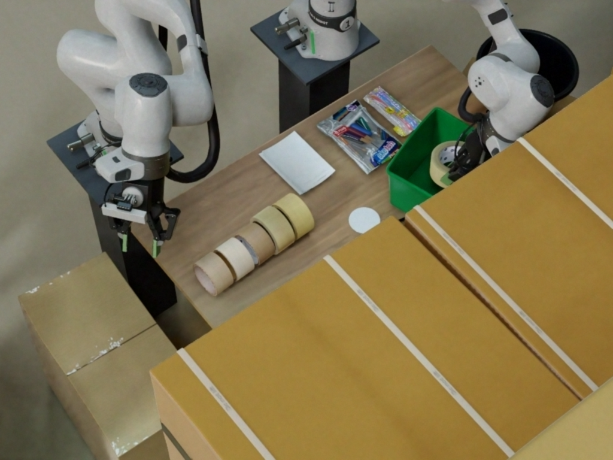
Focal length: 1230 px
Estimate the true distance between the spot at pixel (344, 224) and the large pen pack located at (348, 123). [feet] Number only.
=> 0.9
is the small pastel pen pack located at (405, 123) closer than 4.5 feet to the camera
(yes/no)
=> no
Depth estimate for the large pen pack located at (348, 123), please. [feet] Number only.
=> 9.8
What's the range from the camera to the small tape roll located at (218, 276)? [feet] Number only.
=> 8.8
